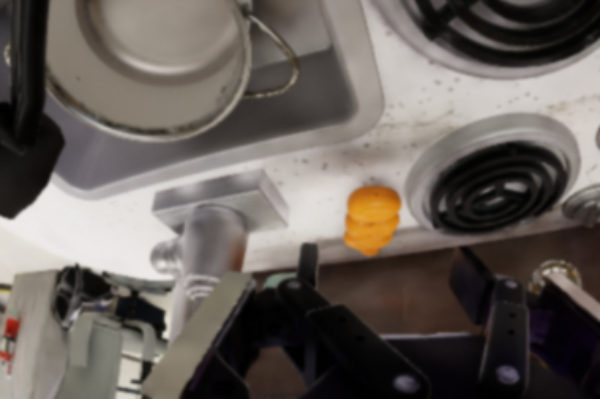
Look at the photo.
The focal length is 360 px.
Prompt: Side of the faucet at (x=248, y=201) with respect to the end effector: left or right?
Response: left

Prompt: Gripper aimed at point (x=243, y=166), within 0.05 m?
Response: no

Prompt: How far is the orange lumpy toy at (x=370, y=235) from the end effector fingertips in m?
Response: 0.087

Prompt: From the tips of the fingers, how far forward along the approach axis is the faucet in m?
Response: 0.064

Prompt: gripper cam: up or down to line up with point (x=356, y=175)?
Response: up

Prompt: Horizontal alignment with point (x=231, y=246) requires moving which way, left or right?
Response: left

Prompt: How much farther forward along the approach axis is point (x=231, y=246) than the fingertips in m?
Response: 0.050

